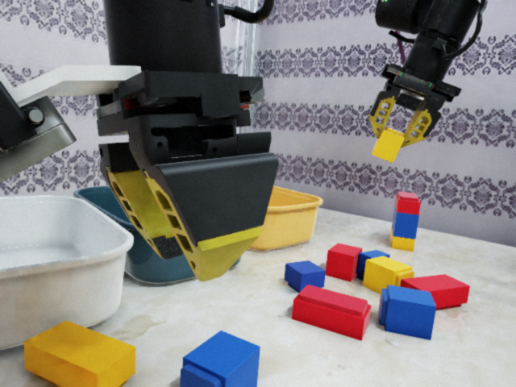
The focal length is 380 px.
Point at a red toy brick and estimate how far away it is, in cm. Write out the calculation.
Location: (344, 312)
Edges: (294, 299), (369, 322)
Apparent size = √((369 - 294)² + (322 - 299)²) = 78 px
Real size ≈ 6.8 cm
Distance from the camera = focal length · real size / apparent size = 380 · 6.8 / 78 = 33.1 cm
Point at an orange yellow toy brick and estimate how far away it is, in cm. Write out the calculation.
Location: (75, 346)
Edges: (24, 353), (135, 353)
Apparent size = 135 - 24 = 111 px
Real size ≈ 7.1 cm
Distance from the camera = focal length · real size / apparent size = 380 · 7.1 / 111 = 24.3 cm
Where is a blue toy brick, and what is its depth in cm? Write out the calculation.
Location: (413, 322)
Edges: (402, 334), (410, 288)
Apparent size = √((410 - 402)² + (334 - 288)²) = 47 px
Real size ≈ 4.3 cm
Distance from the camera = focal length · real size / apparent size = 380 · 4.3 / 47 = 34.8 cm
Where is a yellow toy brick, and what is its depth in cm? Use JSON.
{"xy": [387, 273], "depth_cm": 40.1}
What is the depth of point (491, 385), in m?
0.27
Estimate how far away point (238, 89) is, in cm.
16.5
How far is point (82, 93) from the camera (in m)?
0.19
